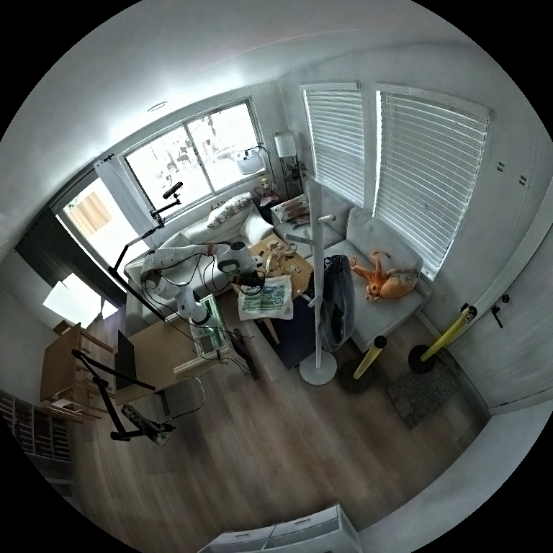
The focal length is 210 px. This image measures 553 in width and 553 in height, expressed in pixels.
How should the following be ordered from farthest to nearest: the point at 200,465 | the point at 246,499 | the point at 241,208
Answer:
the point at 241,208
the point at 200,465
the point at 246,499

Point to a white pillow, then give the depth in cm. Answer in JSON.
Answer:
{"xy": [255, 232], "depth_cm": 243.0}

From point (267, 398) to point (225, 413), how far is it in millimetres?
457

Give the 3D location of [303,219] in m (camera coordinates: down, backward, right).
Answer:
(-0.691, -2.480, 0.326)

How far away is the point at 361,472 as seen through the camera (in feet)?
3.707

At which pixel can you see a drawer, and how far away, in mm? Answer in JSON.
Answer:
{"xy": [333, 508], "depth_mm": 884}

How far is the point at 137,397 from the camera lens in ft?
3.949

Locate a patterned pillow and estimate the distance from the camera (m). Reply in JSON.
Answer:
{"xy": [220, 212], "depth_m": 2.576}

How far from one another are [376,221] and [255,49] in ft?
5.434

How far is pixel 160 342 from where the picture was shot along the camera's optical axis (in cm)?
149.6

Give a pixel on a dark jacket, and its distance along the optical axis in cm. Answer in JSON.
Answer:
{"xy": [331, 320], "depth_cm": 83.5}

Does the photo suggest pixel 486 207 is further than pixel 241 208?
No

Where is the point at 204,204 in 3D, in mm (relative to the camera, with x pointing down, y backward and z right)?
(-988, -2695, -998)

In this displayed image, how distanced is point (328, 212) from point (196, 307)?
1.761 metres

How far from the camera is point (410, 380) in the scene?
1.525 metres

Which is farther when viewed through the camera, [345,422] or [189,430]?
[189,430]

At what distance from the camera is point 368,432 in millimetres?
1355

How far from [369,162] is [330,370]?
1915 mm

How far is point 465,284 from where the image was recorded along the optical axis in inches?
45.55

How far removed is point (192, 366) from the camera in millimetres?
1307

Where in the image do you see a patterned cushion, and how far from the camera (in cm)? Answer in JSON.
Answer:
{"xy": [290, 208], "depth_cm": 254.4}

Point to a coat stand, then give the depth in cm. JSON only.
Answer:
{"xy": [318, 362], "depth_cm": 166.1}

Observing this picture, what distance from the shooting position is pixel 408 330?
6.005ft
